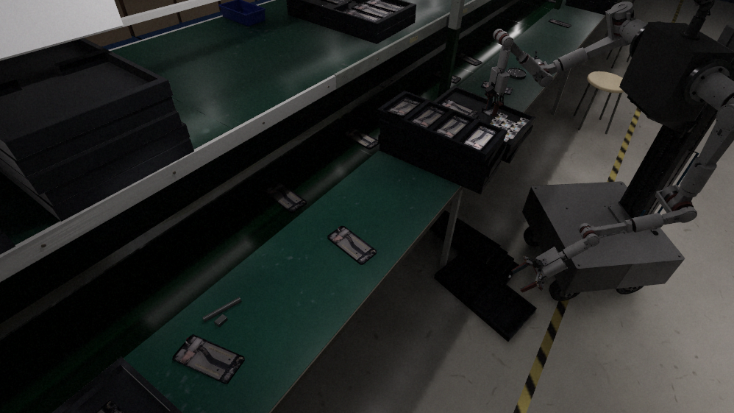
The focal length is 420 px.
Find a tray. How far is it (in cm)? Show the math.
Position in the image: (496, 296)
Edges: (449, 262), (522, 325)
Apparent size = √((522 − 449)² + (325 − 262)²) = 96 px
Actual size ≈ 49.0 cm
Depth = focal length × actual size ÷ apparent size = 420 × 49.0 ÷ 96 = 214.4 cm
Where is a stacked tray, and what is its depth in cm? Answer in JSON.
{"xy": [436, 154], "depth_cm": 166.2}
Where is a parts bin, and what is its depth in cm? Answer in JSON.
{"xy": [242, 16], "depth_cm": 155.5}
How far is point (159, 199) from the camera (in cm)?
149.6
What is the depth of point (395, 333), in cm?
197.8
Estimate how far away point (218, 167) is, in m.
1.655
